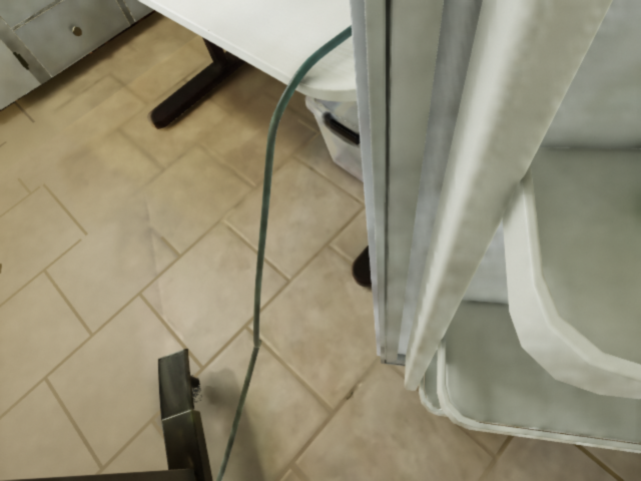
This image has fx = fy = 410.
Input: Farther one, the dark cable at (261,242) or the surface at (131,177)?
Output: The surface at (131,177).
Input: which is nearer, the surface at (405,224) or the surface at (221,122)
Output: The surface at (405,224).
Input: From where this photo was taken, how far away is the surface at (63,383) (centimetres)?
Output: About 104.3 centimeters.
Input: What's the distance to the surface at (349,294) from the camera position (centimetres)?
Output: About 105.1 centimeters.
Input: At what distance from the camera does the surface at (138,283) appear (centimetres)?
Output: About 115.1 centimeters.
